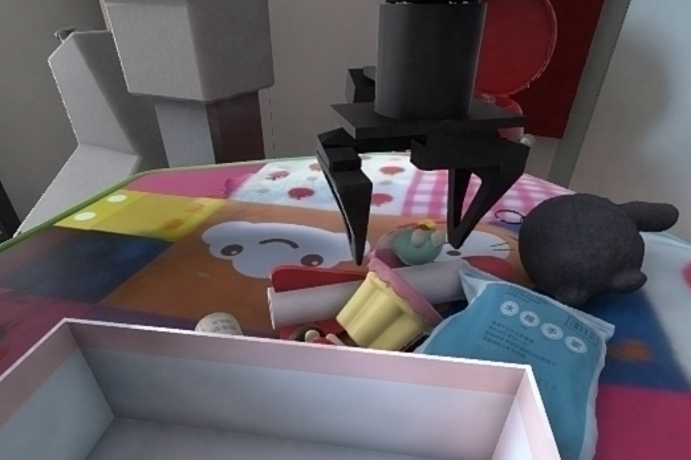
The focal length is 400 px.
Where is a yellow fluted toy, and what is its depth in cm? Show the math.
Position in the image: (385, 328)
Endpoints: (353, 295), (409, 347)
Size in pixels = √((409 - 353)² + (347 - 295)²) = 76 px
True size ≈ 4.4 cm
Distance from the camera = focal length × true size / size in pixels = 400 × 4.4 / 76 = 23.2 cm
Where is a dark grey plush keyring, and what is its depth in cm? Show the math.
Position in the image: (580, 239)
Endpoints: (581, 193), (606, 294)
Size in pixels = √((606 - 581)² + (294 - 193)²) = 104 px
True size ≈ 6.9 cm
Distance from the camera = focal length × true size / size in pixels = 400 × 6.9 / 104 = 26.5 cm
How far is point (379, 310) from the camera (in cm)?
21.4
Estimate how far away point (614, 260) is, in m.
0.253
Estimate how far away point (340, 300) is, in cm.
25.5
